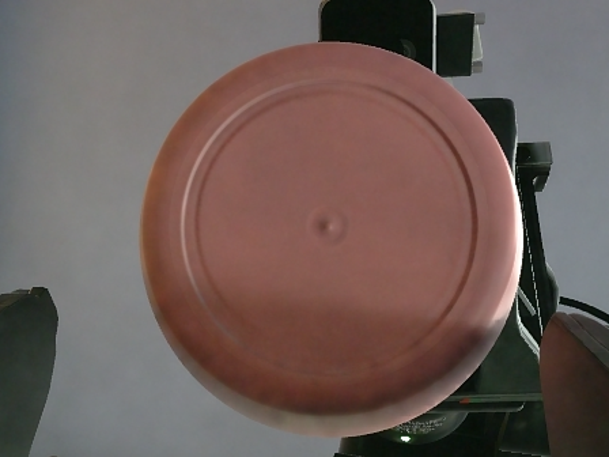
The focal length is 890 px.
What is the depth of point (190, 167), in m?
0.126
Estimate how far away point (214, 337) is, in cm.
12.5
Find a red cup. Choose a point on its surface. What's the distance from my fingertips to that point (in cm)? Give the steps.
Where the fingertips would meet: pixel (292, 291), depth ≈ 14.1 cm
Red cup: pixel (401, 241), depth ≈ 12.4 cm
Ahead = object depth - fingertip depth = 12.4 - 14.1 = -1.7 cm
Right of the fingertips ≈ 1.5 cm
Down from the fingertips ≈ -0.7 cm
Total distance = sqrt(ahead^2 + right^2 + down^2) = sqrt((-1.7)^2 + 1.5^2 + (-0.7)^2) = 2.4 cm
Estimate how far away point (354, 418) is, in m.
0.129
